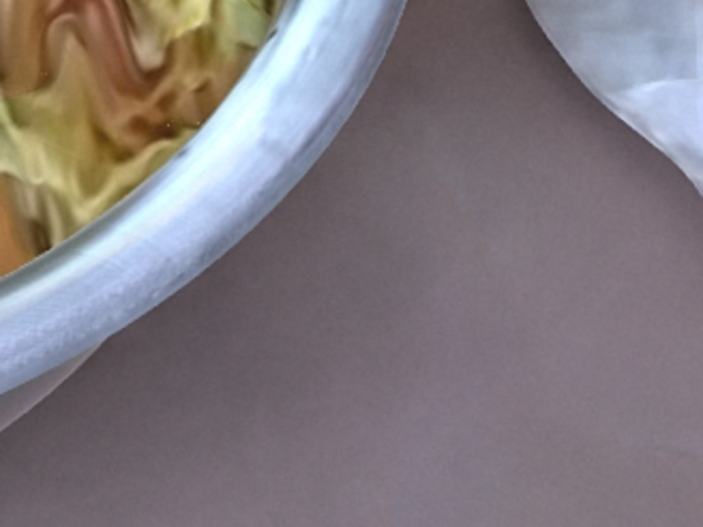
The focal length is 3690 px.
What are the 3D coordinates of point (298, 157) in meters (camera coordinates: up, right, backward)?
(0.029, -0.014, -0.994)

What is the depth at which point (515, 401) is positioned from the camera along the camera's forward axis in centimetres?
113.6

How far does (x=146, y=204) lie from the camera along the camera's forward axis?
3.198 feet

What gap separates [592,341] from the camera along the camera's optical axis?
1.155 metres

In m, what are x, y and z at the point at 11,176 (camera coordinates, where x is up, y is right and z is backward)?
(0.025, -0.097, -1.053)

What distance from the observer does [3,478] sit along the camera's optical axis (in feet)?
3.615

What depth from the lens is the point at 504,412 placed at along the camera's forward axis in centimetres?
113.3

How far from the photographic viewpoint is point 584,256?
118.0cm

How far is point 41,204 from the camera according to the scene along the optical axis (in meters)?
1.052

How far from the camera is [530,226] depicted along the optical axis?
3.894 ft
